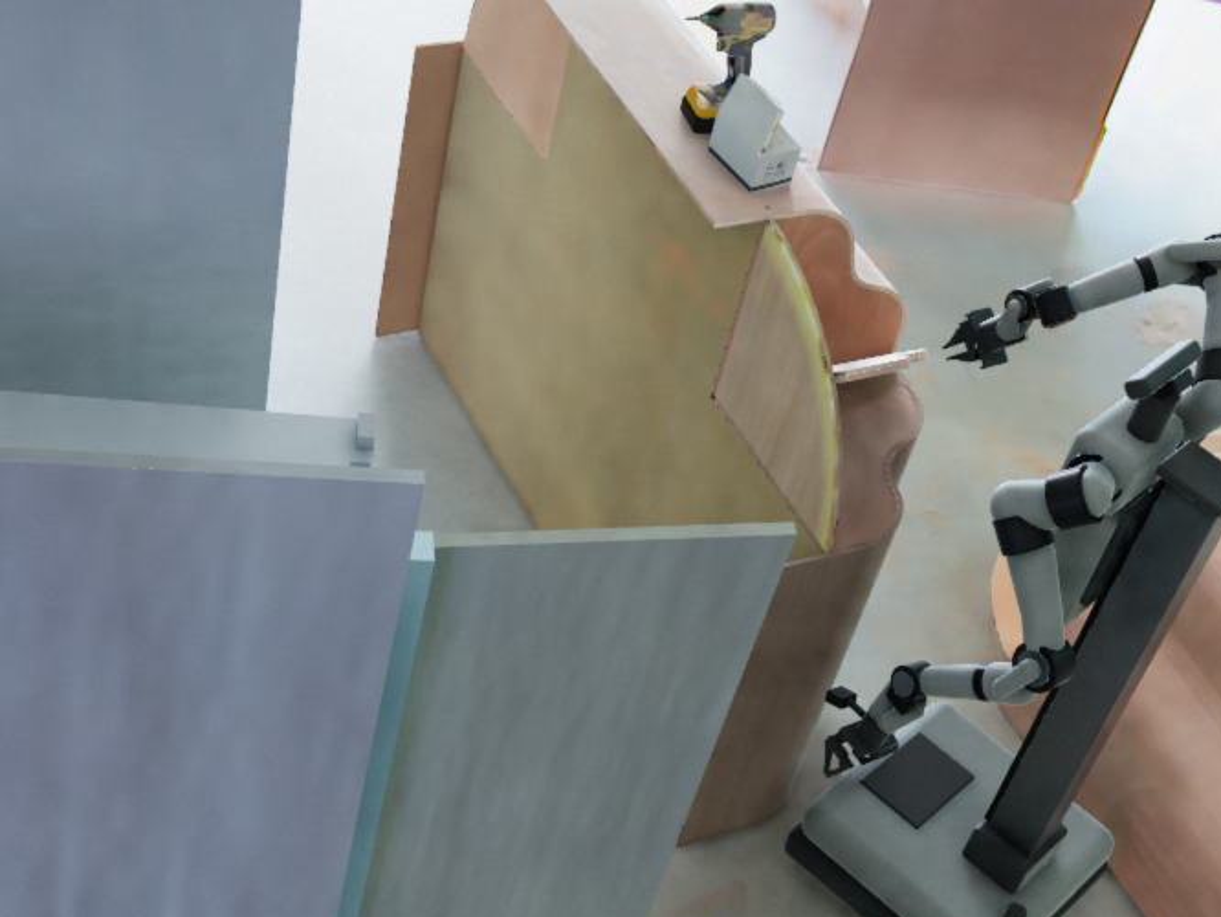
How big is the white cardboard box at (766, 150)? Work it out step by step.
Real size ≈ 17.3 cm
Opposite edges: (721, 104), (792, 176)
Size in the image = √((792 − 721)² + (176 − 104)²) = 101 px
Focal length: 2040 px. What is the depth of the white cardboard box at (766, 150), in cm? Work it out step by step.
Distance = focal length × real size ÷ size in the image = 2040 × 17.3 ÷ 101 = 349.4 cm
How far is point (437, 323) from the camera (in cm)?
484.6
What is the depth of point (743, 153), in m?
3.48
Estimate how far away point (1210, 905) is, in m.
3.98
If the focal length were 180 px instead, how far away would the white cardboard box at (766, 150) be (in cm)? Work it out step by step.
Distance = focal length × real size ÷ size in the image = 180 × 17.3 ÷ 101 = 30.8 cm
